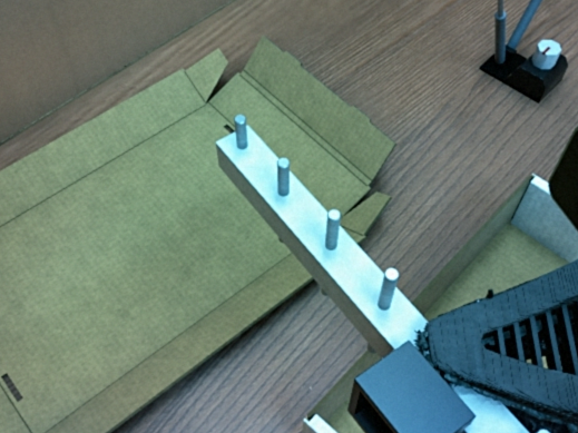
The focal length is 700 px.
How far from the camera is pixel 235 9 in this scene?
74.7 centimetres

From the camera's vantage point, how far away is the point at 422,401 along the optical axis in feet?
0.62

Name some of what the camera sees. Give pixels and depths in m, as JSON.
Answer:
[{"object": "white bar", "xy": [421, 397], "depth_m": 0.189}, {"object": "knobbed black block", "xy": [535, 71], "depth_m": 0.663}]

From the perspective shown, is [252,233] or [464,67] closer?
[252,233]

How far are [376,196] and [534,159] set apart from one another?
0.17 metres

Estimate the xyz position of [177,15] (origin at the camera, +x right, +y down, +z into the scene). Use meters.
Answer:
(-0.113, -0.204, 0.703)

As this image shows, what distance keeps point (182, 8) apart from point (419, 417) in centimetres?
59.7

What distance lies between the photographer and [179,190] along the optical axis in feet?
1.99

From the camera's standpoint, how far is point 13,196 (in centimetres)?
58.8

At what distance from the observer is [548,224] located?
565mm

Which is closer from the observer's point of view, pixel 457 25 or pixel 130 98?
pixel 130 98

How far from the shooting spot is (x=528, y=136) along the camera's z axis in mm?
656

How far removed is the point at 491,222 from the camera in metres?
0.53

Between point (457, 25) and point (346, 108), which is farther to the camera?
point (457, 25)

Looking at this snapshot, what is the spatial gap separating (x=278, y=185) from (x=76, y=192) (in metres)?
0.41

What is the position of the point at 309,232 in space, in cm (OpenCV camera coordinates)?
(0.6, 0.5, 22.6)

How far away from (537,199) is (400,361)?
1.317 ft

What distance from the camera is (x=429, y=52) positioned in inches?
28.18
